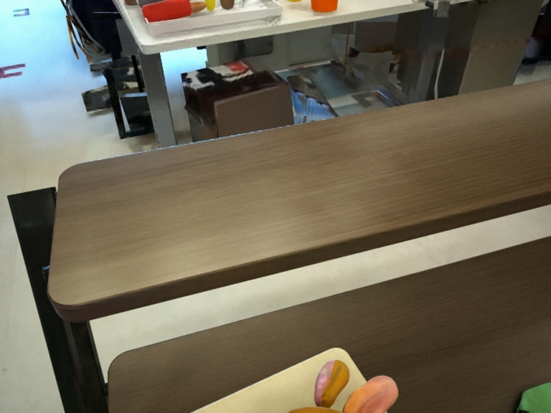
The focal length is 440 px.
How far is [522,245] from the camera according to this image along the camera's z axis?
450 mm

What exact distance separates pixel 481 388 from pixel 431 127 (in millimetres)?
214

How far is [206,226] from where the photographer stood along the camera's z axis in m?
0.293

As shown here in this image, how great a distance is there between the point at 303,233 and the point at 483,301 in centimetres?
21.5

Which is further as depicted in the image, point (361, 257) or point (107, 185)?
point (361, 257)

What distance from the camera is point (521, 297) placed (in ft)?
1.318

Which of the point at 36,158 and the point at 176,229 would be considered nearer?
the point at 176,229

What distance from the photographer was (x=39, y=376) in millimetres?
1096

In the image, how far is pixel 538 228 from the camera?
1.473m

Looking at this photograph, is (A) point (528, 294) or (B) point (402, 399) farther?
(A) point (528, 294)

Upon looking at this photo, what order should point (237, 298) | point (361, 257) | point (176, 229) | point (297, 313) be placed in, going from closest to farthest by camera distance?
point (176, 229) → point (297, 313) → point (237, 298) → point (361, 257)

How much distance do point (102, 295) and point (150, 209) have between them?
0.076 meters

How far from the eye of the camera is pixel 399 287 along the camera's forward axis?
41.3 cm

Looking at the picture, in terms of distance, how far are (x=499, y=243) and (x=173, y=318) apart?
3.411ft

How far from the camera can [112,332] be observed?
1188 mm

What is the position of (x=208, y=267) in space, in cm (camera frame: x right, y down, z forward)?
(-4.0, 3.7, 26.5)

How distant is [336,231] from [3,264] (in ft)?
4.635

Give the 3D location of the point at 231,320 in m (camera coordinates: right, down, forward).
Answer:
(-0.121, 0.313, 1.212)

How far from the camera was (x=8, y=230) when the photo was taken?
4.900 feet

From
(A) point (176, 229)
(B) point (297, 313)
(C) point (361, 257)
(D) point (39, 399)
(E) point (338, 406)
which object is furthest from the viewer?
(C) point (361, 257)

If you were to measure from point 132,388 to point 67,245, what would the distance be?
0.133 meters

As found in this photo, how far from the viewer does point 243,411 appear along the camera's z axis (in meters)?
0.216

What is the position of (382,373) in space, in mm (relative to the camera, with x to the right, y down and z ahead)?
(84, 132, 349)
